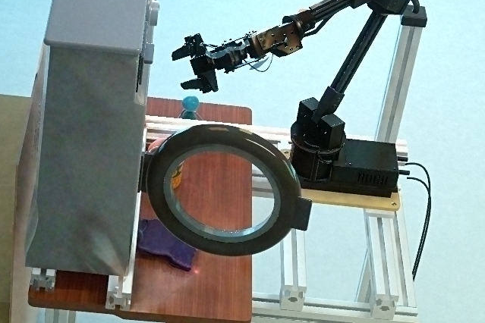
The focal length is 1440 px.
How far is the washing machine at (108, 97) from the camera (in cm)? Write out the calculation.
True size ≈ 15.4 cm
Endpoints: (43, 91), (147, 101)
Size in pixels = √((147 - 43)² + (101 - 91)²) = 104 px
Distance = focal length × true size / size in pixels = 1440 × 15.4 / 104 = 213.2 cm
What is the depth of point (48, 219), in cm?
227.1
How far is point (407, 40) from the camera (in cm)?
258.4
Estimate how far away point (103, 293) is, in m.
2.364
